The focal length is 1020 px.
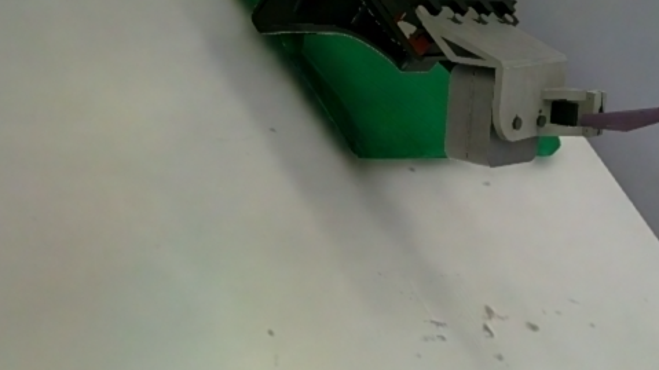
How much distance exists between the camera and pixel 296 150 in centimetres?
50.2

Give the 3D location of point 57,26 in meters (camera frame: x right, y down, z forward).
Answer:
(-0.116, -0.068, 0.458)

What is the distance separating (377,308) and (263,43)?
168mm

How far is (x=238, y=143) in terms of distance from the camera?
47.9 cm

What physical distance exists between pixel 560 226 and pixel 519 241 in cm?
5.4

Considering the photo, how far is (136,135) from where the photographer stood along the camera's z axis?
44.1cm

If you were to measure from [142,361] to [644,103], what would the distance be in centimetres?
48.0

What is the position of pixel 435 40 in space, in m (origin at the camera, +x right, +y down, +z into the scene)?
(0.045, -0.061, 0.431)

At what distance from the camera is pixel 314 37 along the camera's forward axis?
0.57 m

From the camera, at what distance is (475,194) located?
1.893 feet

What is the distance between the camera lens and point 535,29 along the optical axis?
0.79m

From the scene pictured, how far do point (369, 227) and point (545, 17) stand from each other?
13.98 inches

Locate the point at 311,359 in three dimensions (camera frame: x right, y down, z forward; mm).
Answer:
(-7, 70, 413)

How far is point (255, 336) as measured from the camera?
404mm

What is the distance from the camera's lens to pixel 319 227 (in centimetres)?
47.3

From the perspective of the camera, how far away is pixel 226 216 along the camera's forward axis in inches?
17.34

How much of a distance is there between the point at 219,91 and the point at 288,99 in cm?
4.4
